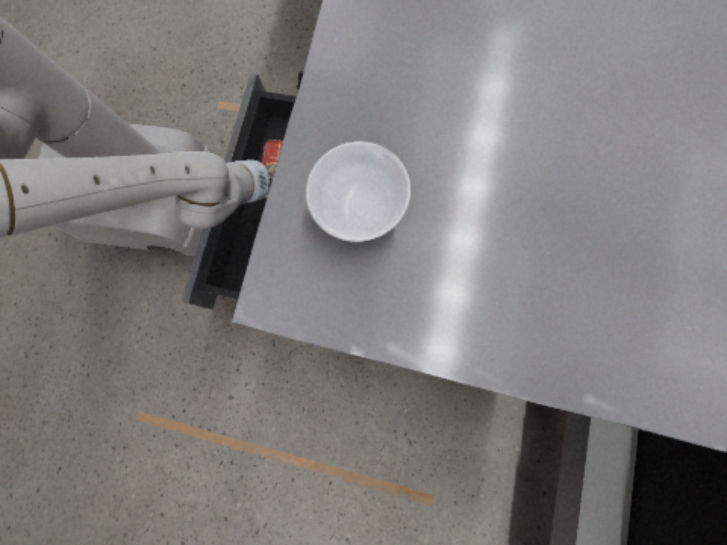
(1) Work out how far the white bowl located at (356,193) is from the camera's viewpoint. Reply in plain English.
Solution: The distance between the lens and the white bowl located at (356,193) is 2 feet.
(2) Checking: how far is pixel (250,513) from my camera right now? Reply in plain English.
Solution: The camera sees pixel (250,513) at a depth of 4 feet.
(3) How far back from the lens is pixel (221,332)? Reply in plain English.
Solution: The camera sees pixel (221,332) at a depth of 5 feet.
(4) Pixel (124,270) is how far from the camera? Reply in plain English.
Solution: The camera sees pixel (124,270) at a depth of 5 feet.
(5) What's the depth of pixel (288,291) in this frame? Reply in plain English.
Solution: The distance between the lens and pixel (288,291) is 2 feet.
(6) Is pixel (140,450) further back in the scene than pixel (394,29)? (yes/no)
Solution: Yes.
